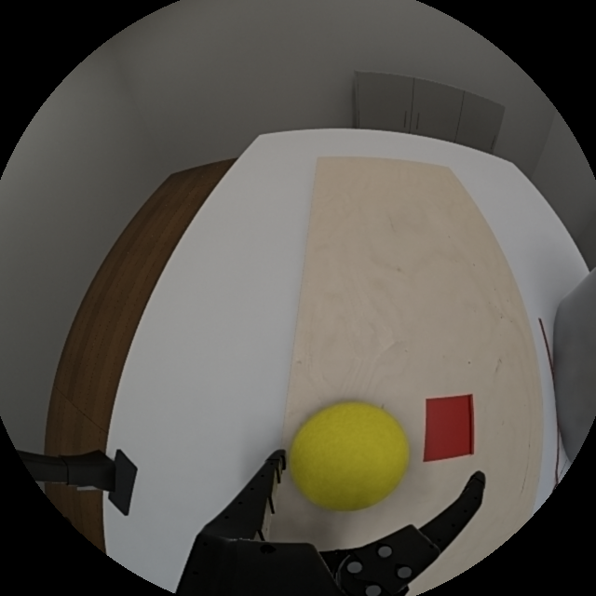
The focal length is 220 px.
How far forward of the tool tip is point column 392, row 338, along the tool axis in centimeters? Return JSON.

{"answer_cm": 6.0}

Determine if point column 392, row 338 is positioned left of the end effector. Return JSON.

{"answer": false}

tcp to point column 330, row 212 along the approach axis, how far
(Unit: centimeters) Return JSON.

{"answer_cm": 15.3}

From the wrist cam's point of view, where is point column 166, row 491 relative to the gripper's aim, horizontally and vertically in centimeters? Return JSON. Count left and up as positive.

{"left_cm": 12.7, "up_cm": -9.0}

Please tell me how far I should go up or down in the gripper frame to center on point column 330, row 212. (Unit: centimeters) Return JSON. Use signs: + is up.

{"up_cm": 17.6}

